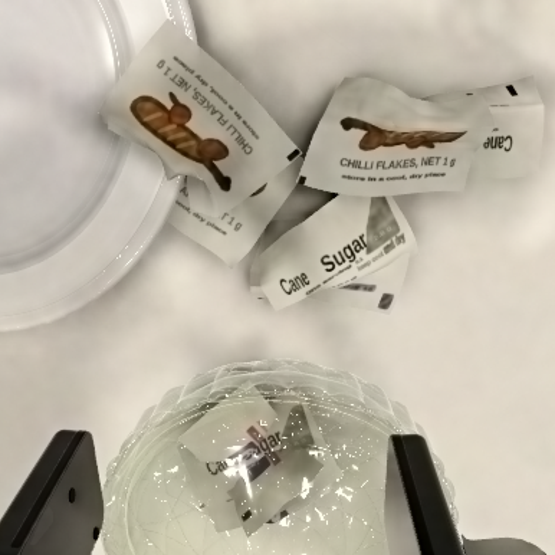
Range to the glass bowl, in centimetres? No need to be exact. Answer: Somewhere near 19 cm.
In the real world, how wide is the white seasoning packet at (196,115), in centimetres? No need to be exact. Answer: About 4 cm across.
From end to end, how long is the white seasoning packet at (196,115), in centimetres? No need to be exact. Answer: around 6 cm
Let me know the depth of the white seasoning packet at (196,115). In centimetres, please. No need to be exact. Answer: Roughly 20 cm from the viewpoint.
